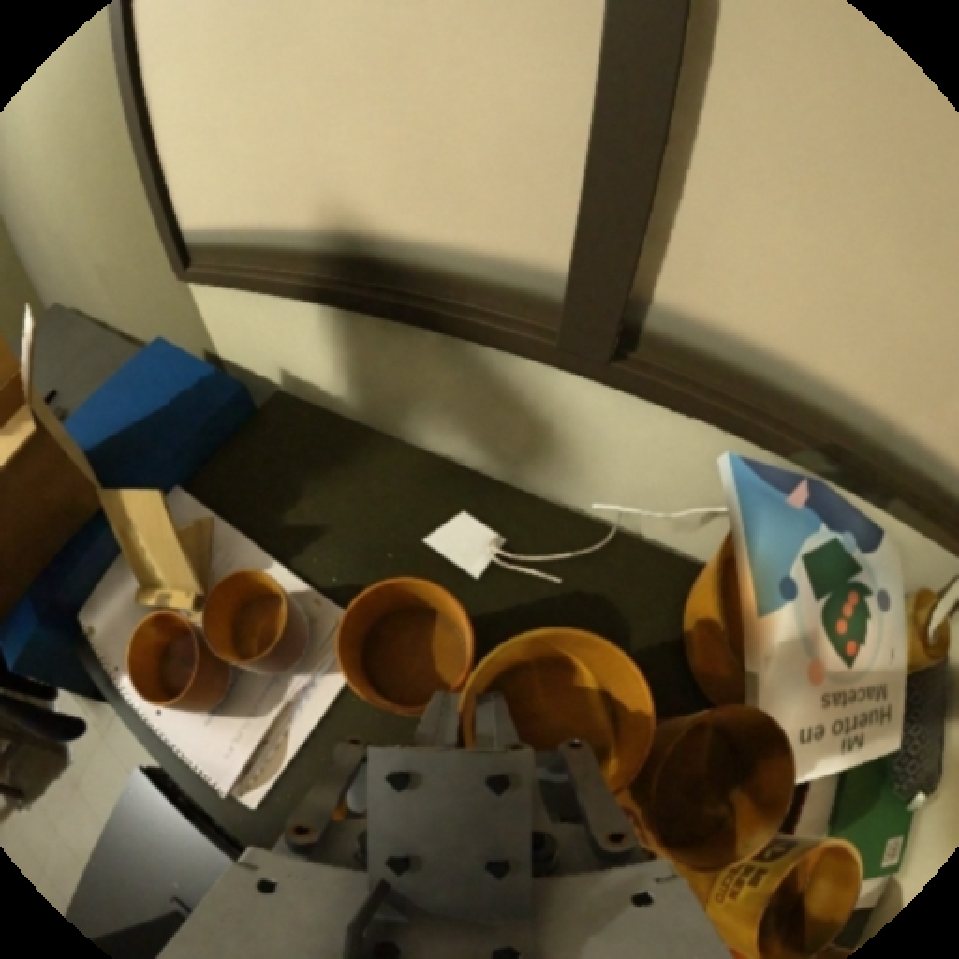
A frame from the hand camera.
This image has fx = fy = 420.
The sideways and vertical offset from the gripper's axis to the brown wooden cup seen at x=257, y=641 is 19.3 cm left and 1.9 cm down.
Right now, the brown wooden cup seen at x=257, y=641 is 24.1 cm from the gripper tips.
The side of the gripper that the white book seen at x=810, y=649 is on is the right.
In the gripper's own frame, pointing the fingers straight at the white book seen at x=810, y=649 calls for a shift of 25.6 cm right and 1.3 cm down.
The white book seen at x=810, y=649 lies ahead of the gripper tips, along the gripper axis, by 5.5 cm.
